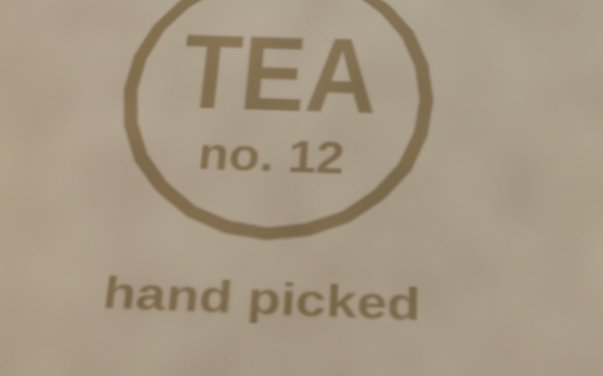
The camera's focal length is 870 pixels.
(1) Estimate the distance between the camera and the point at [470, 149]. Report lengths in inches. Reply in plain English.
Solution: The point at [470, 149] appears at a camera distance of 5.8 in.
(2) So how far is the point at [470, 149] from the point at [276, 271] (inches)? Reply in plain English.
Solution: The distance from the point at [470, 149] to the point at [276, 271] is 1.5 in.
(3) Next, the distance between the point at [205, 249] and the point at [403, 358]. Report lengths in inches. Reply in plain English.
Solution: The 3D distance between the point at [205, 249] and the point at [403, 358] comes to 1.5 in.
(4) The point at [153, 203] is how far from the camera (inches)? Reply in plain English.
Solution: The scene depth at the point at [153, 203] is 5.8 in.
